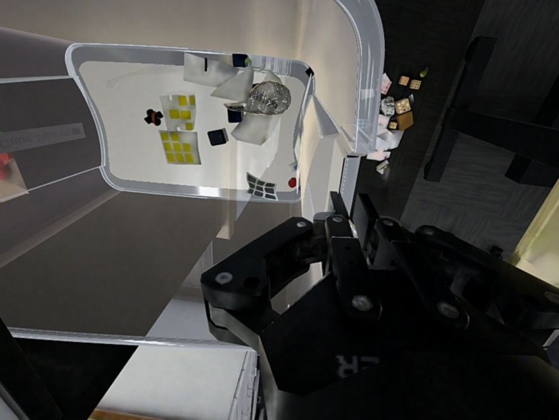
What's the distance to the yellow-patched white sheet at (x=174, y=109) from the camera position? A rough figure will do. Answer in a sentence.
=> The yellow-patched white sheet at (x=174, y=109) sits about 42 cm away.
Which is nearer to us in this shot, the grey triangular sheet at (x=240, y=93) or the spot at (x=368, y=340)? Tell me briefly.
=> The spot at (x=368, y=340), it seems.
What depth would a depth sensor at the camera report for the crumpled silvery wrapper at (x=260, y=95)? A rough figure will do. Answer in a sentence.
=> The crumpled silvery wrapper at (x=260, y=95) sits about 37 cm away.
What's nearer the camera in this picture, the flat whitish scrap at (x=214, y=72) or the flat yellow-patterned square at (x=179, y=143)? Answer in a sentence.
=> The nearer one is the flat whitish scrap.
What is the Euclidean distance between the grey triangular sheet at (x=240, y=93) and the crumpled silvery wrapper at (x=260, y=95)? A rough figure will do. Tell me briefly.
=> About 3 cm, straight-line.
